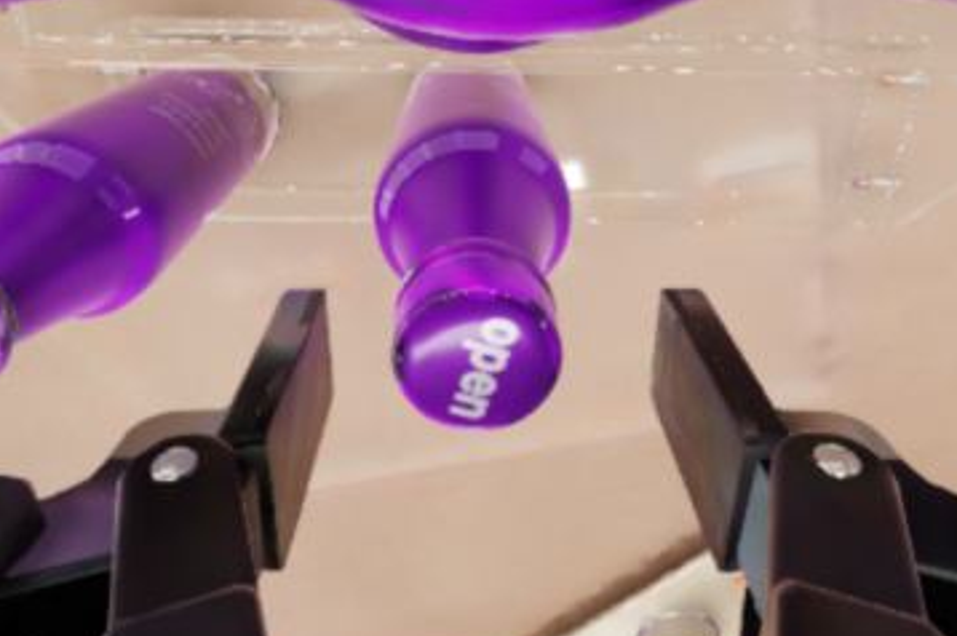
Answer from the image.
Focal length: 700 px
Operator: How far laterally do the gripper fingers have to travel to be aligned with point (664, 565)?
[A] left 10.5cm [B] right 10.5cm
Robot: B
Operator: Must the jaws be moved left so they line up with point (557, 180)?
[A] No [B] Yes
Robot: A
Operator: How far away from the viewer does point (664, 565) sit?
[A] 10.6cm [B] 38.9cm [C] 5.5cm [D] 20.3cm
Robot: B
Operator: Up or down, going by the wrist camera, to point the end effector at point (557, 180)?
[A] up [B] down
Robot: A
Operator: What's the along-axis gap between the gripper tips and point (557, 180)?
[A] 4.9cm [B] 2.3cm
Robot: A
